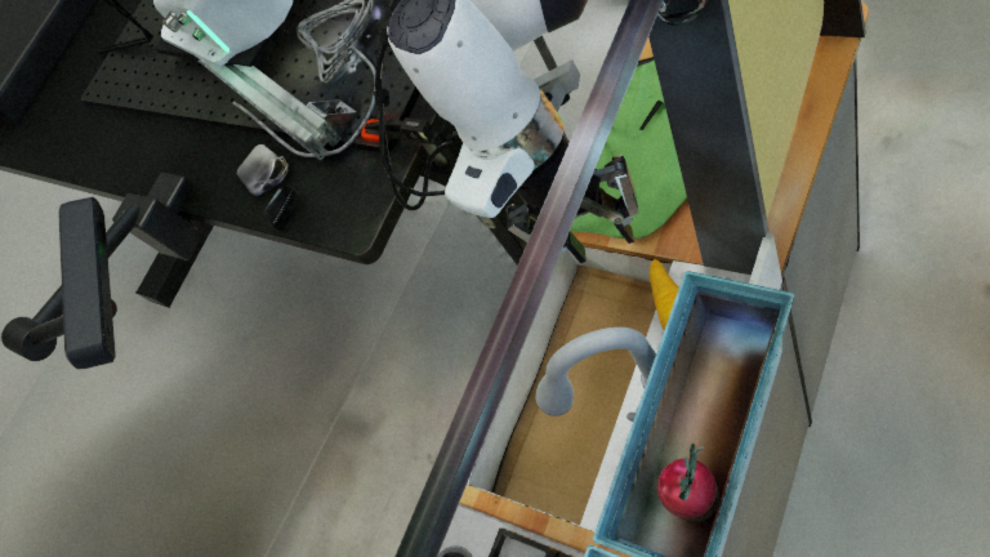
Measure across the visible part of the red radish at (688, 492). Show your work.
Physical span ≈ 5.2 cm
Edges: (676, 459), (697, 518)
Span in pixels = √((697 − 676)² + (518 − 459)²) = 63 px
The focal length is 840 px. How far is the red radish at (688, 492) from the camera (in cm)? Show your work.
Distance = focal length × physical span / span in pixels = 840 × 5.2 / 63 = 69.3 cm
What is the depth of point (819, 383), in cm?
139.5
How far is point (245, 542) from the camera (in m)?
1.705
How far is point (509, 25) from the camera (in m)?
0.761
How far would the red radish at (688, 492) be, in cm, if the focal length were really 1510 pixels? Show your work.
Distance = focal length × physical span / span in pixels = 1510 × 5.2 / 63 = 124.6 cm
